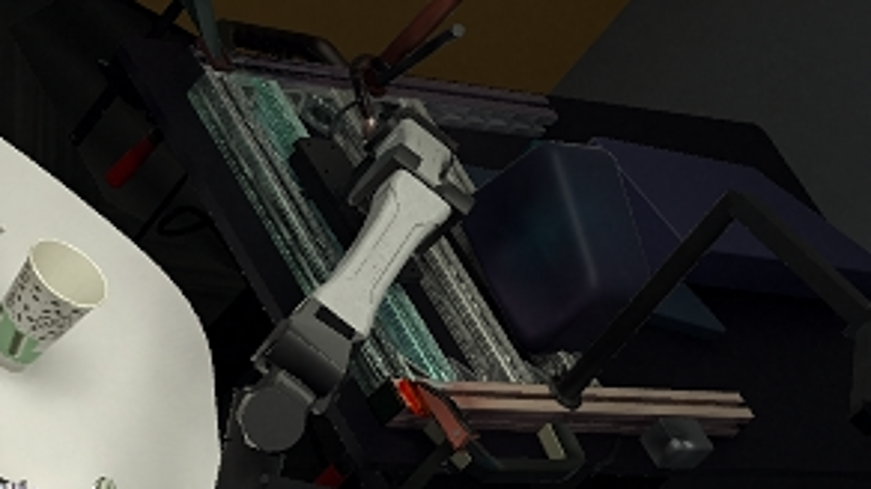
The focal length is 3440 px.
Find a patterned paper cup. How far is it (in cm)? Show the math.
Position in the image: (76, 281)
Edge pixels: (11, 372), (80, 252)
Apparent span = √((80 − 11)² + (372 − 252)²) = 138 px
Actual span ≈ 13.5 cm
Depth = focal length × actual span ÷ apparent span = 3440 × 13.5 ÷ 138 = 336.5 cm
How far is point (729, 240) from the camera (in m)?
4.109
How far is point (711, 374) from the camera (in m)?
4.037
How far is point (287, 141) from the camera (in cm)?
373.1
